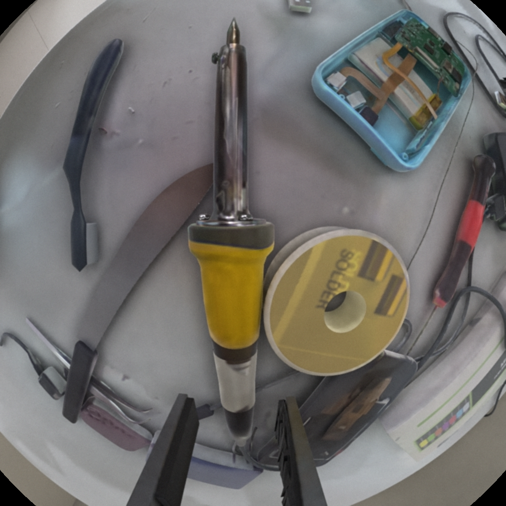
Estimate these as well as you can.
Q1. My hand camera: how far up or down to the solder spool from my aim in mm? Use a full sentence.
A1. Measured in the wrist cam image, the solder spool's vertical distance from the end effector's aim line is 35 mm up.

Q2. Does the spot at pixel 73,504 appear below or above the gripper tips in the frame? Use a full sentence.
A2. The spot at pixel 73,504 appears below the gripper tips in the frame.

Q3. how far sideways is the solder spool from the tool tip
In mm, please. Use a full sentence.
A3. With respect to the gripper tips, the lateral displacement of the solder spool is 48 mm right.

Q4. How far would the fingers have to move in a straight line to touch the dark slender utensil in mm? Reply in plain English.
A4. Distance from the fingertips to the dark slender utensil: 163 mm.

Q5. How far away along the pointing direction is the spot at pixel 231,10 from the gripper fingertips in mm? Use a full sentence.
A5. Projected onto the approach axis, the distance from the fingertips to the spot at pixel 231,10 comes to 30 mm.

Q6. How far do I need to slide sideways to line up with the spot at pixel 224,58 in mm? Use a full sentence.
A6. Measured sideways from the fingers, the position of the spot at pixel 224,58 is 4 mm left.

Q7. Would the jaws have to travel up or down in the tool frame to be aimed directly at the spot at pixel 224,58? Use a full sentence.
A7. For pointing at the spot at pixel 224,58, the required vertical shift in the tool frame is up.

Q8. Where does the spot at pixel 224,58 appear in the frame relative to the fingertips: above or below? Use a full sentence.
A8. The spot at pixel 224,58 appears above the fingertips in the frame.

